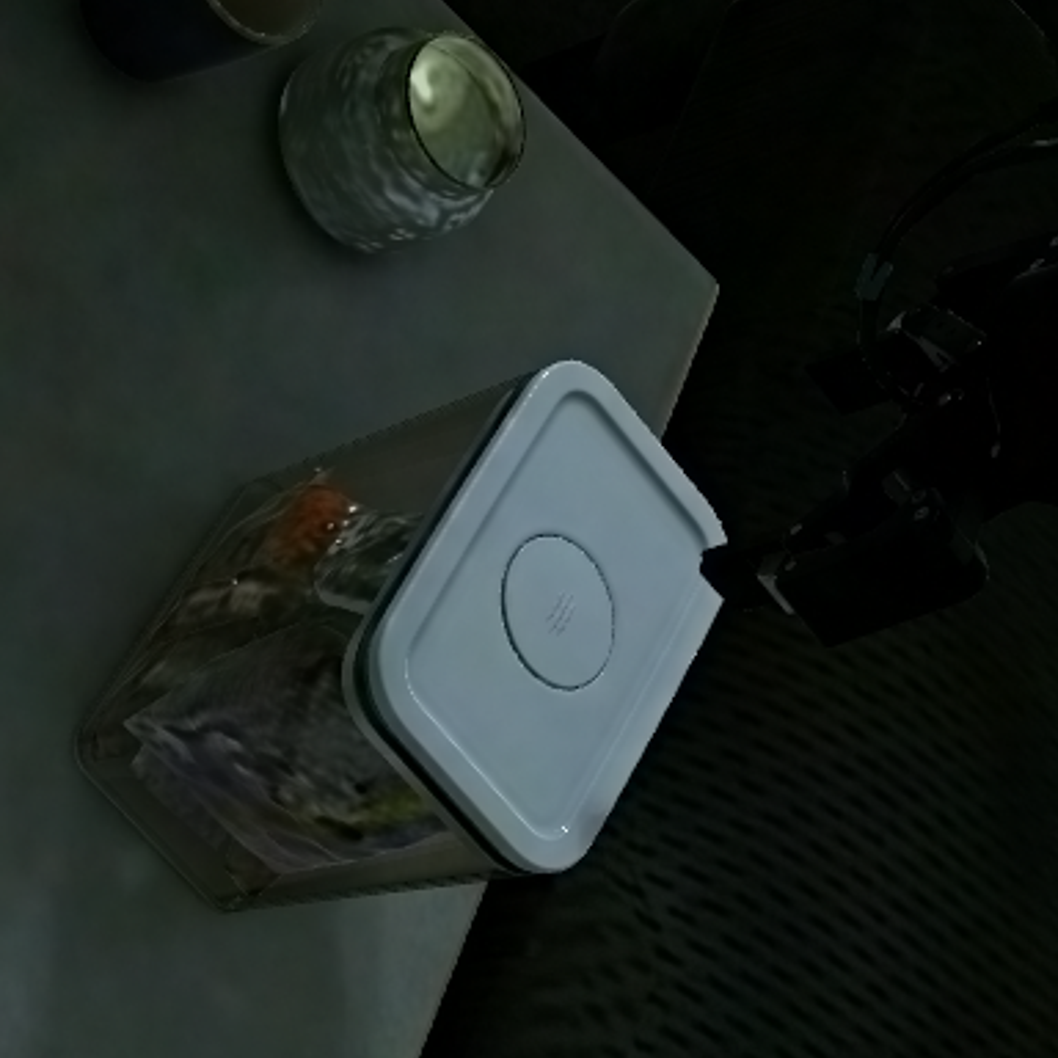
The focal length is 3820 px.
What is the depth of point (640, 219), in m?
1.548
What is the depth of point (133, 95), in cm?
135.0
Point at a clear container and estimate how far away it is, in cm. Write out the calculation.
Pixel: (257, 783)
Edge pixels: (301, 463), (303, 903)
Apparent span = √((303 − 301)² + (903 − 463)²) = 440 px
Actual span ≈ 15.5 cm
Distance = focal length × actual span ÷ apparent span = 3820 × 15.5 ÷ 440 = 134.6 cm
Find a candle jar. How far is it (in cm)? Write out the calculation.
Pixel: (420, 122)
Edge pixels: (286, 178), (517, 91)
Apparent span = √((517 − 286)² + (178 − 91)²) = 247 px
Actual span ≈ 9.1 cm
Distance = focal length × actual span ÷ apparent span = 3820 × 9.1 ÷ 247 = 140.7 cm
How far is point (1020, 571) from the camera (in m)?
1.714
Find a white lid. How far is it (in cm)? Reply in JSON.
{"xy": [513, 588], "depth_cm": 122.3}
